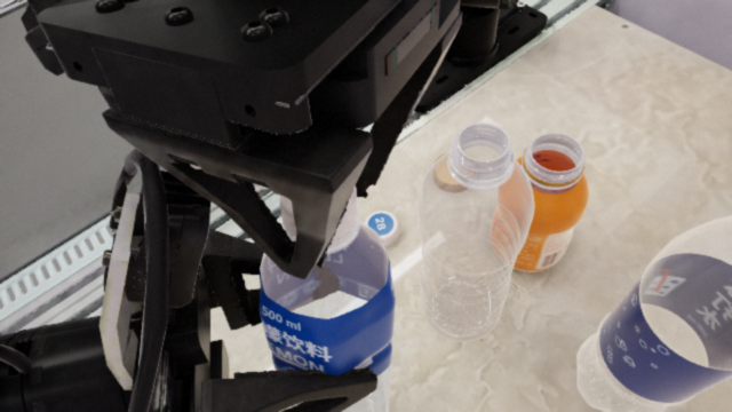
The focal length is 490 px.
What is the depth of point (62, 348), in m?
0.216
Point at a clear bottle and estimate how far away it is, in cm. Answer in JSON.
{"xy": [493, 210], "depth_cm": 23.5}
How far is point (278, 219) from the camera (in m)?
0.459
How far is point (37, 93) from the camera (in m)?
0.598
